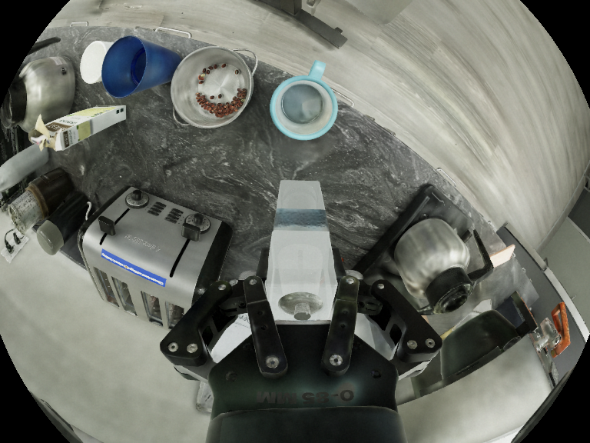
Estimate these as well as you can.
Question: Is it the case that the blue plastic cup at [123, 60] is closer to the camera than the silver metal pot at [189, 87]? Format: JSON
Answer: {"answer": true}

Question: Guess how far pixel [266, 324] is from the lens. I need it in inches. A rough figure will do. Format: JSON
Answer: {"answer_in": 4}

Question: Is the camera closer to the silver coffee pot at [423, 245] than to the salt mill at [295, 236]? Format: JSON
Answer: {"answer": false}

